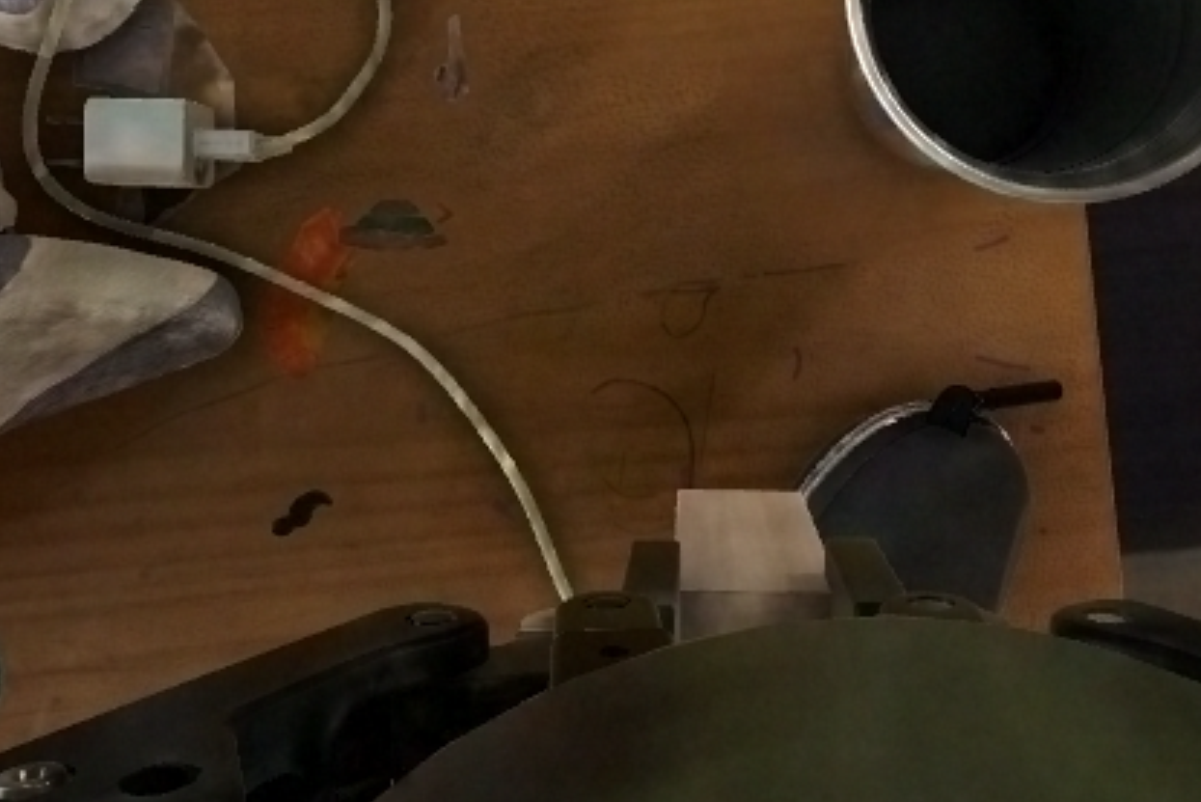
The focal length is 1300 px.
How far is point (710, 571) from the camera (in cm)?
19.3
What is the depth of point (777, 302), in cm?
40.7
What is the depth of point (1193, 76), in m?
0.31
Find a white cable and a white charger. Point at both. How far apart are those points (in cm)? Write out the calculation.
White cable: pixel (389, 331), depth ≈ 40.1 cm
White charger: pixel (140, 125), depth ≈ 37.6 cm
Gap in the image plane ≈ 9.0 cm
Depth gap = 40.1 - 37.6 = 2.5 cm
Straight-line distance = sqrt(gap in the image plane^2 + depth gap^2) = sqrt(9.0^2 + 2.5^2) = 9.3 cm
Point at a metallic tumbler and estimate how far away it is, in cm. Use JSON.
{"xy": [1086, 68], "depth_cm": 38.5}
